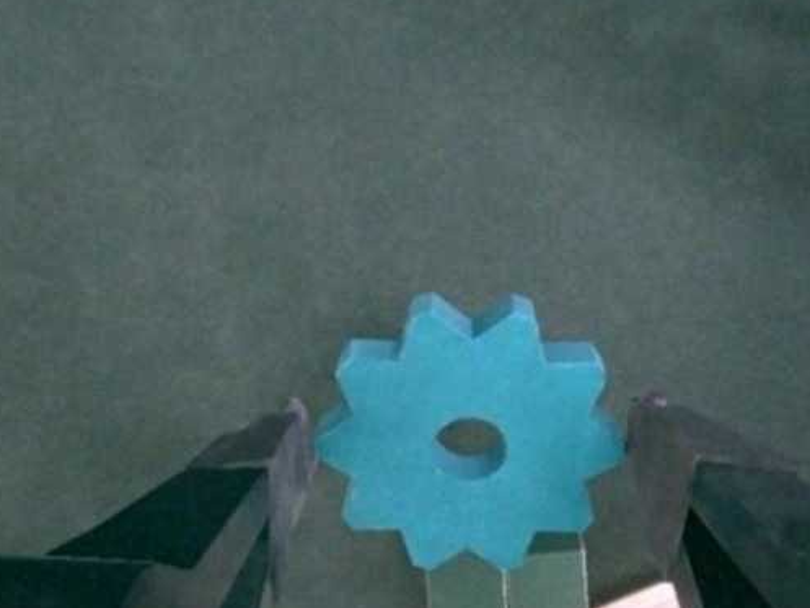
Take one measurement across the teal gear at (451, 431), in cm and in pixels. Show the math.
Actual size: about 5.2 cm
Endpoints: (316, 431), (620, 431)
Size in pixels = 620 - 316 = 304 px
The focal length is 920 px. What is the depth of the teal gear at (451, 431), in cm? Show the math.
Depth = focal length * actual size / size in pixels = 920 * 5.2 / 304 = 15.7 cm
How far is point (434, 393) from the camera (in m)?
0.153
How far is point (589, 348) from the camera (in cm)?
15.6
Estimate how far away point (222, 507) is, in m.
0.119
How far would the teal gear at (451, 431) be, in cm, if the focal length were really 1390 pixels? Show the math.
Depth = focal length * actual size / size in pixels = 1390 * 5.2 / 304 = 23.8 cm
